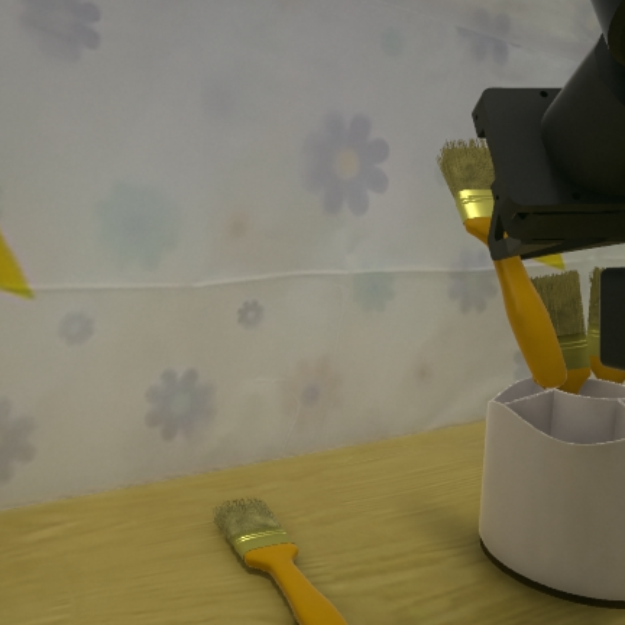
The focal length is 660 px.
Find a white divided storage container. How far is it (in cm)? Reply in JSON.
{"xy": [612, 544], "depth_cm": 37.5}
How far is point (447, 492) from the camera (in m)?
0.535
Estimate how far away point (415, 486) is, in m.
0.545
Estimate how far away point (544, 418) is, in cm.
42.0
